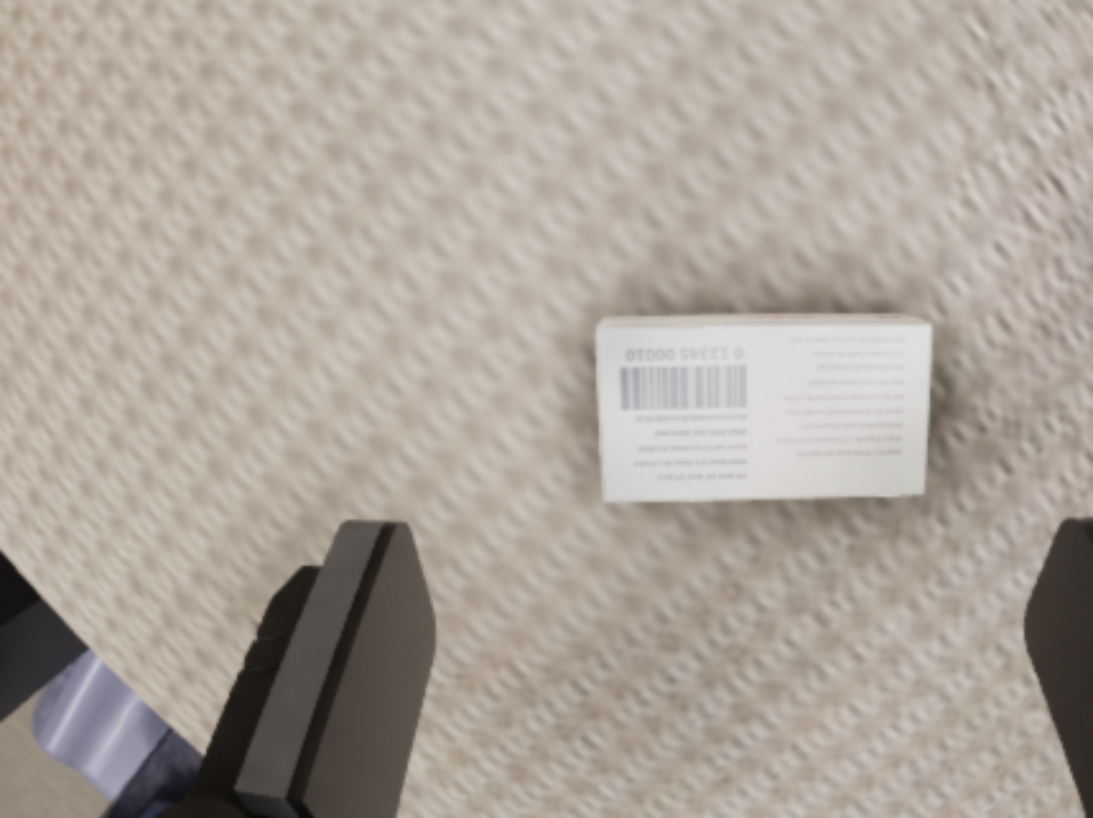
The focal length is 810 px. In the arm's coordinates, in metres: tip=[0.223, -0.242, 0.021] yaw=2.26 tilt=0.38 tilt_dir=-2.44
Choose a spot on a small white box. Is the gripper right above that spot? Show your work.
Small white box: at (793, 386)
Going straight down, the gripper lands at: (721, 468)
Error right in the image ≈ 0.011 m
Error up in the image ≈ 0.014 m
Image right, in the arm's axes = (cos(yaw), sin(yaw)) = (cos(2.26), sin(2.26)) = (-0.636, 0.772)
Image up, in the arm's axes = (-sin(yaw), cos(yaw)) = (-0.772, -0.636)
Move = error right · image right + error up · image up = 0.011 · (-0.636, 0.772) + 0.014 · (-0.772, -0.636) = (-0.018, 0.000) m
Target = tip + move = (0.223, -0.242) + (-0.018, 0.000) = (0.205, -0.242) m
Length of the move = √((-0.018)² + 0.000²) = 0.018 m
Lined up (within 0.02 m)? 0.018 < 0.02, so yes
